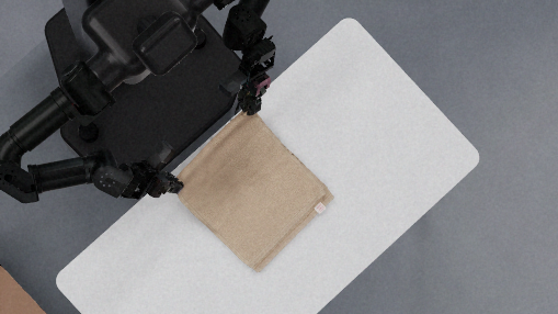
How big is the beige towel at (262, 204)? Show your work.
True span ≈ 38.0 cm
Opposite edges: (207, 145), (294, 237)
Span in the image = sqrt((294 - 207)^2 + (237 - 145)^2) = 127 px
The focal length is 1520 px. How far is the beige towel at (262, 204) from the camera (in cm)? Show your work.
Depth = focal length * true span / span in the image = 1520 * 38.0 / 127 = 454.8 cm
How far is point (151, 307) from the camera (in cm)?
445.9
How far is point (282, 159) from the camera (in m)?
4.512
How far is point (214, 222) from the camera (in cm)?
448.2
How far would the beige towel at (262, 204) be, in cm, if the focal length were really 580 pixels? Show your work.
Depth = focal length * true span / span in the image = 580 * 38.0 / 127 = 173.5 cm
